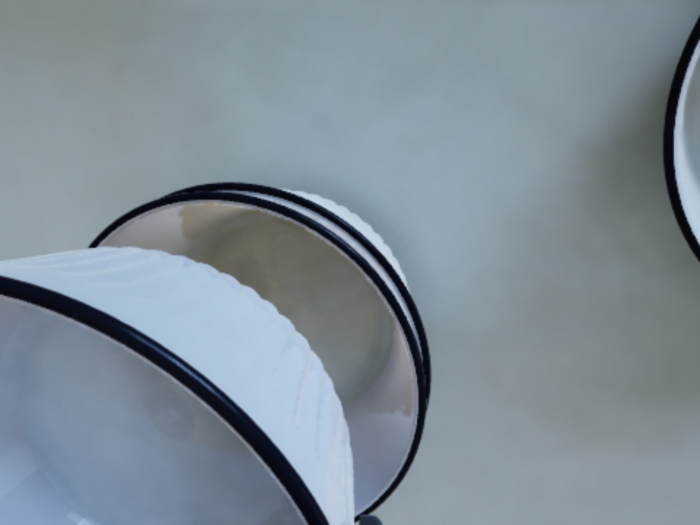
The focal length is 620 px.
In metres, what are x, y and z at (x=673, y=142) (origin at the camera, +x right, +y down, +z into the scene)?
(0.075, -0.028, 0.146)

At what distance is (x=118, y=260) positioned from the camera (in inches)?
4.30

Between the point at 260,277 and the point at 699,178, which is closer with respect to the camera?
the point at 699,178

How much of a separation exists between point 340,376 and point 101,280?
5.85 inches

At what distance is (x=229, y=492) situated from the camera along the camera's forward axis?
0.152 m

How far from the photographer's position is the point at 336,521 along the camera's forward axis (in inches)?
3.49

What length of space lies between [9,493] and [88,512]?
20 millimetres

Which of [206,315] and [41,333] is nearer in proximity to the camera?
[206,315]

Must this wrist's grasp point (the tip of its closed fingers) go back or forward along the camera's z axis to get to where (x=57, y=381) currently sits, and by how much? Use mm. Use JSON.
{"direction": "forward", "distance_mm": 45}

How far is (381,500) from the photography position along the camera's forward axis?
18.1 centimetres

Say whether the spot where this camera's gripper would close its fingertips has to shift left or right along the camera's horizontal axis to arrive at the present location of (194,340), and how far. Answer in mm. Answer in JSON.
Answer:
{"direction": "left", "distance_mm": 21}

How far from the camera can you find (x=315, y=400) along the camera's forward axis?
0.358ft

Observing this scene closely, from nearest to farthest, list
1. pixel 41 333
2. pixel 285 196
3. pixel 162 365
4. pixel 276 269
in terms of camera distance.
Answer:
pixel 162 365 → pixel 41 333 → pixel 285 196 → pixel 276 269

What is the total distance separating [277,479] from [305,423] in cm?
1.8

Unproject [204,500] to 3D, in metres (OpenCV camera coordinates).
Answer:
(-0.036, 0.060, 0.155)

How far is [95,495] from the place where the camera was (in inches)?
6.33

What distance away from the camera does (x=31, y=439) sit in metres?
0.156

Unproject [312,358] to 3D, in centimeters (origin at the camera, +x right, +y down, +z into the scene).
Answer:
(-0.7, 1.9, 12.4)

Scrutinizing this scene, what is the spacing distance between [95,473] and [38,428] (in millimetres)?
18

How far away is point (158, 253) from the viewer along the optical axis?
0.123m

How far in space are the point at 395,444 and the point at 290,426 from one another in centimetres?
10.0

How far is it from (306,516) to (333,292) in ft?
0.465

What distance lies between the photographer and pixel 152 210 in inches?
6.62

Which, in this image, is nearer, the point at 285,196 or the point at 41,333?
the point at 41,333

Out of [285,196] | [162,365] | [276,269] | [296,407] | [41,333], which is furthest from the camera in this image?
[276,269]

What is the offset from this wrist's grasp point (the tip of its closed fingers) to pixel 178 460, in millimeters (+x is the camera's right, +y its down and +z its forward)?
(-41, -1, 44)

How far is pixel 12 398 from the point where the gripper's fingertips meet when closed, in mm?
94
